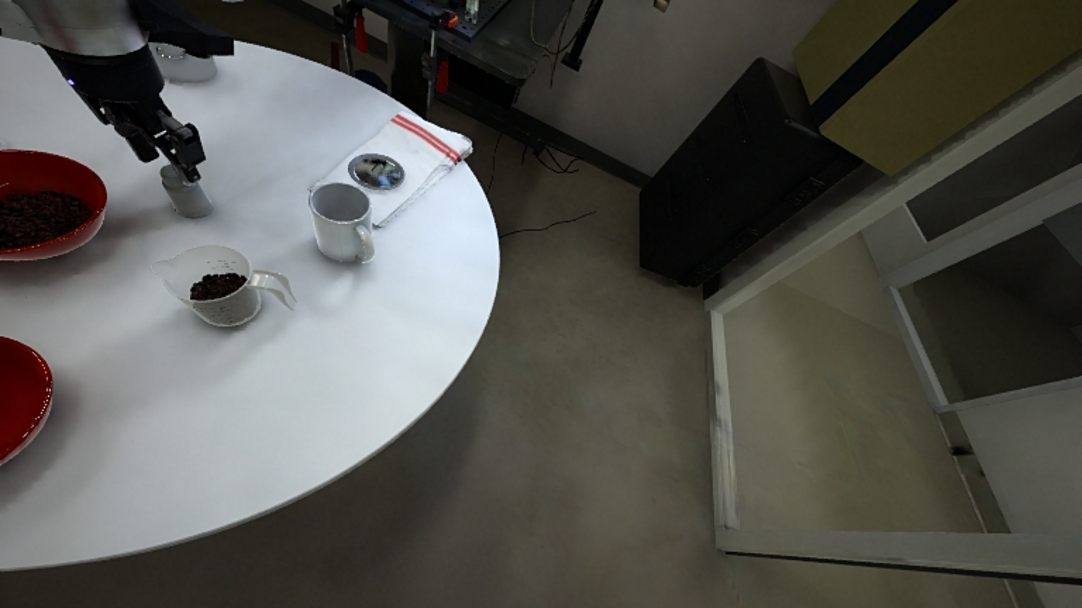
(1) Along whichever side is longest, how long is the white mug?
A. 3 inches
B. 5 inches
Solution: B
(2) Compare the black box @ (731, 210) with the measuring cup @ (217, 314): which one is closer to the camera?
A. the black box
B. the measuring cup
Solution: B
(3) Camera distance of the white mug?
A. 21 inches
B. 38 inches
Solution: A
